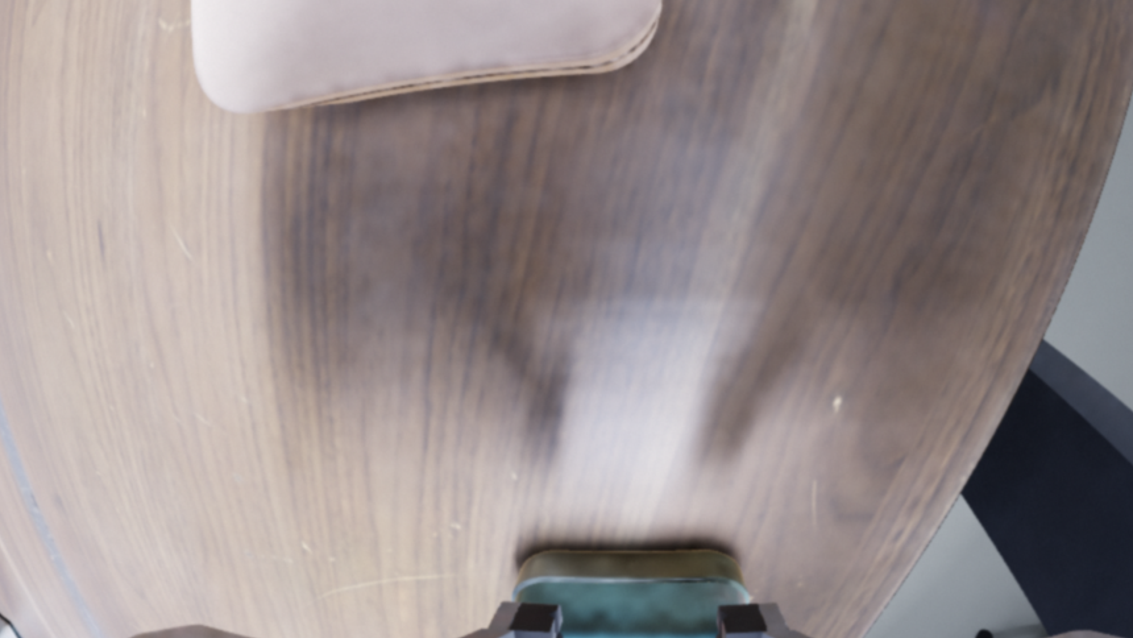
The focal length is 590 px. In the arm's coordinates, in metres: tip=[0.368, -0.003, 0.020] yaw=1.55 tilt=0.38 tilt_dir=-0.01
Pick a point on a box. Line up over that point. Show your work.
Box: at (575, 562)
Going straight down, the gripper lands at: (640, 493)
Gap right in the image ≈ -0.023 m
Gap up in the image ≈ -0.022 m
Image right, in the arm's axes = (cos(yaw), sin(yaw)) = (cos(1.55), sin(1.55)) = (0.021, 1.000)
Image up, in the arm's axes = (-sin(yaw), cos(yaw)) = (-1.000, 0.021)
Move = gap right × image right + gap up × image up = -0.023 × (0.021, 1.000) + (-0.022) × (-1.000, 0.021) = (0.022, -0.023) m
Target = tip + move = (0.368, -0.003) + (0.022, -0.023) = (0.390, -0.026) m
Distance to move = √(0.022² + (-0.023)²) = 0.032 m
Lined up already (within 0.02 m)? 0.032 ≥ 0.02, so no
